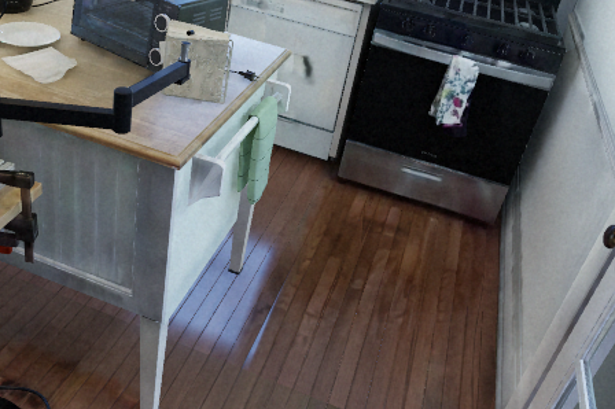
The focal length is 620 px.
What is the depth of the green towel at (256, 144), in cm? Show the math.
True size ≈ 30.1 cm
Opposite edges: (248, 198), (264, 98)
Size in pixels = √((264 − 248)² + (198 − 98)²) = 101 px
Depth = focal length × true size / size in pixels = 620 × 30.1 / 101 = 184.8 cm
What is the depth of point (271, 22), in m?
2.862
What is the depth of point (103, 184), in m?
1.435
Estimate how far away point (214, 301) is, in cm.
221.1
